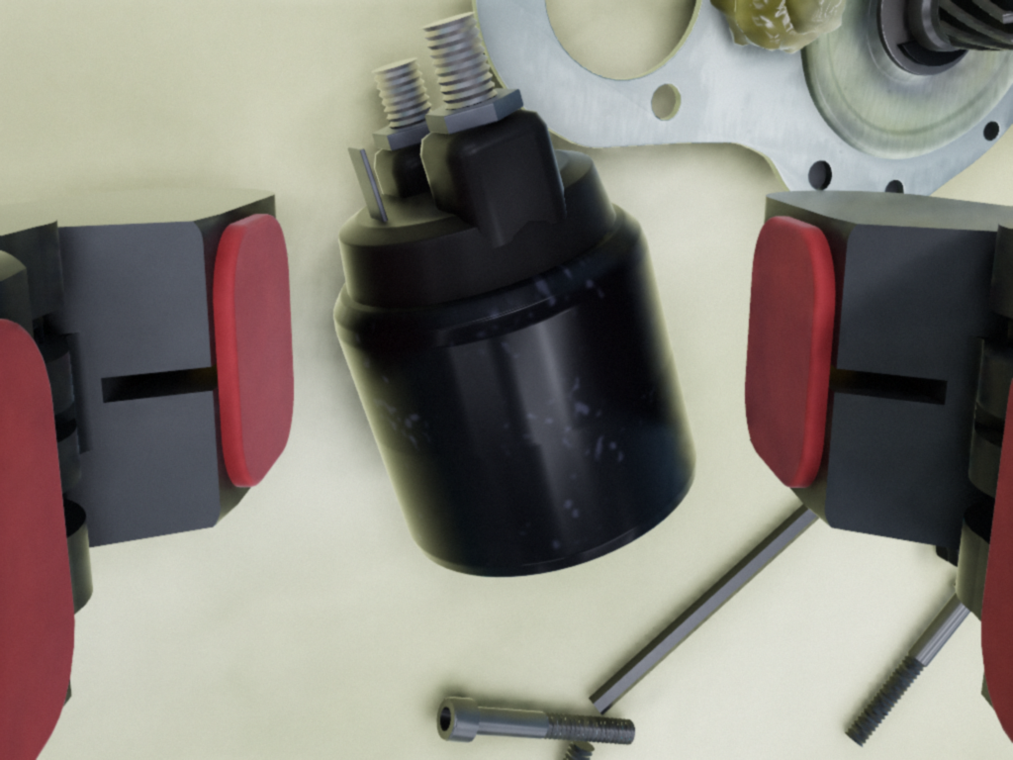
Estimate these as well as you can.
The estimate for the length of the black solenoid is 84 millimetres.
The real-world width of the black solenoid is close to 49 millimetres.
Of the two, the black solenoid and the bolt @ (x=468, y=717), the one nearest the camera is the black solenoid.
